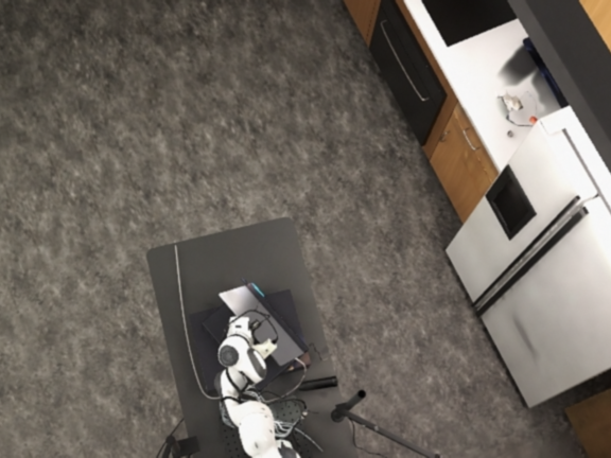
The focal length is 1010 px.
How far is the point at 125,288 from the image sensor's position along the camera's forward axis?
4.923 m

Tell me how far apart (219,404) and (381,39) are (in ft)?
6.867

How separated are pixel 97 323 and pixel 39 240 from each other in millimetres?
522

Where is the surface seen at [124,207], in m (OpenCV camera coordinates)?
(-0.910, -0.109, 5.055)

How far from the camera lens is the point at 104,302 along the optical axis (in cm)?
489.6

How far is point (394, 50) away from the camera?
4.740 metres

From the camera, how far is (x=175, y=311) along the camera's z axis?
390.1 cm

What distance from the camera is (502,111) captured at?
14.264 feet

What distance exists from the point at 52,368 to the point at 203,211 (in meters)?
1.061

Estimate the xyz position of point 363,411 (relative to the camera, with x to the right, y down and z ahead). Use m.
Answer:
(0.275, 0.870, 4.798)

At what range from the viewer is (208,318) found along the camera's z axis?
376.5 cm

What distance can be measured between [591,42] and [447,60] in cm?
192.4

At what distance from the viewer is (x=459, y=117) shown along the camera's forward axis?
448.1 centimetres

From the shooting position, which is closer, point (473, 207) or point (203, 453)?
point (203, 453)

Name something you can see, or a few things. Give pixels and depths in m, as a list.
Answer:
- black cylinder (314, 386): 3.813 m

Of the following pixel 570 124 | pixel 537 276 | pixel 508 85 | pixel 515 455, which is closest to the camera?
pixel 570 124

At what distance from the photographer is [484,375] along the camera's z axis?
16.024 feet

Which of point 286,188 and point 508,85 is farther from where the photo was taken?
point 286,188
